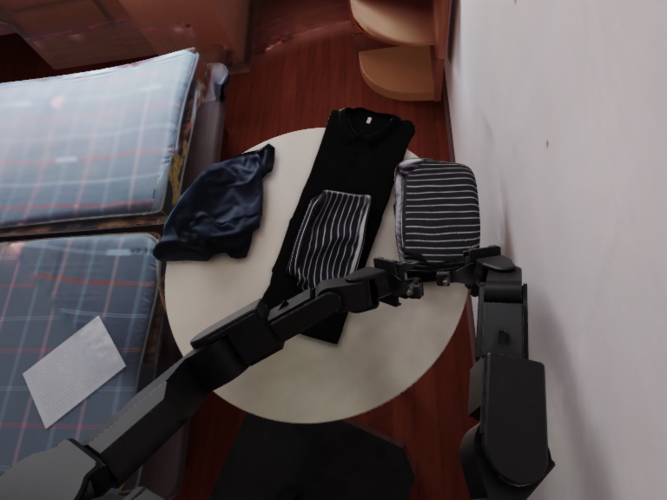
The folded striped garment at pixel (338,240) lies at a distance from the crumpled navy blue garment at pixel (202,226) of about 376 mm.
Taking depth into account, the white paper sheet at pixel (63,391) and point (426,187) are 1251 mm apart.
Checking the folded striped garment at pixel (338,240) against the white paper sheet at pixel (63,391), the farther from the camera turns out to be the white paper sheet.
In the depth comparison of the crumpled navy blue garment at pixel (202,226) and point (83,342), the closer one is the crumpled navy blue garment at pixel (202,226).
